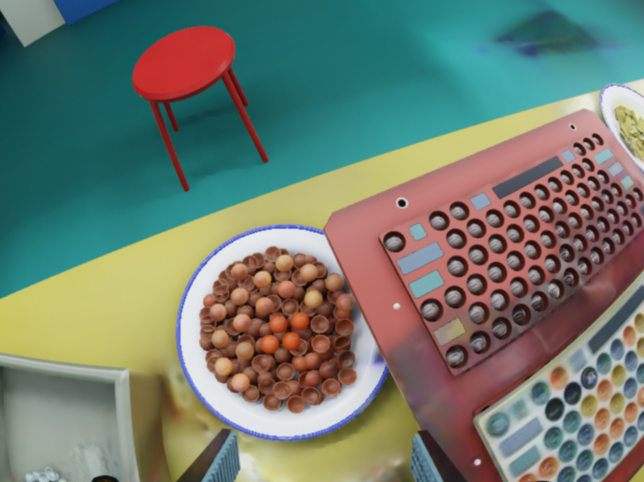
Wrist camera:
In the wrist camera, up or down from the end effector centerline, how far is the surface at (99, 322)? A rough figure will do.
Move 2cm up.
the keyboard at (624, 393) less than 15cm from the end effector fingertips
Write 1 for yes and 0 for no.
0
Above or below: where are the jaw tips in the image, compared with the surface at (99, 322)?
In the image, the jaw tips are below the surface at (99, 322).
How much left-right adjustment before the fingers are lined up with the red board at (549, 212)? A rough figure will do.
Best guess: 19cm right.
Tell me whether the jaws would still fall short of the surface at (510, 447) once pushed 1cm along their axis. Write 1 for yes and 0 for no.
1
